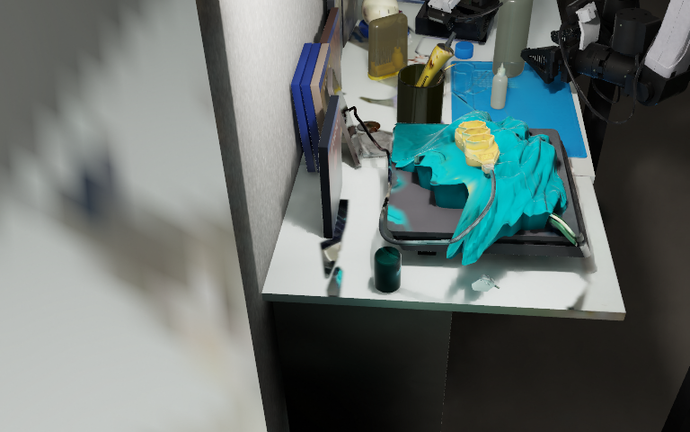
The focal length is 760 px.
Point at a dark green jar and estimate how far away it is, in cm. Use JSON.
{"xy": [383, 265], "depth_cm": 102.2}
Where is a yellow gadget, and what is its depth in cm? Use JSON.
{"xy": [484, 148], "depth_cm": 106.1}
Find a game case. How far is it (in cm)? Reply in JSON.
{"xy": [328, 197], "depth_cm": 109.2}
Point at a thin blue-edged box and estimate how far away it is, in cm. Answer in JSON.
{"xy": [310, 157], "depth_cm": 125.0}
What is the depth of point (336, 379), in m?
1.21
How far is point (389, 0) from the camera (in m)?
1.59
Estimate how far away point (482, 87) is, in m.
1.46
